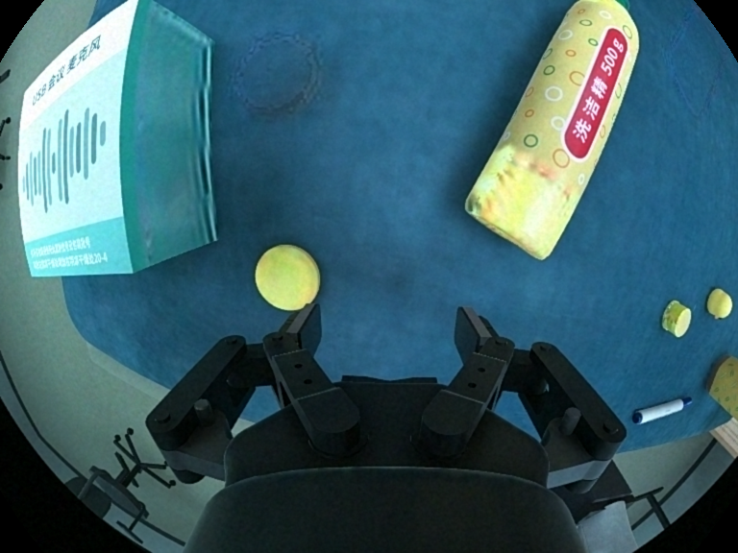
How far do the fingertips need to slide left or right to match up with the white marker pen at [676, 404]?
41.1 centimeters right
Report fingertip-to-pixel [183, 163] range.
About 16.2 centimeters
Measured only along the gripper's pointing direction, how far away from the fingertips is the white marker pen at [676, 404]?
About 3.7 centimeters
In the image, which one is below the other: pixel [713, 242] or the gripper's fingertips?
The gripper's fingertips
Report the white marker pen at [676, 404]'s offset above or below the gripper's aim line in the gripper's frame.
16.3 centimeters down
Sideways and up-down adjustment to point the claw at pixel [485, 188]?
5.0 centimeters right, 7.2 centimeters up
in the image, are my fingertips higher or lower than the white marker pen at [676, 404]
Higher
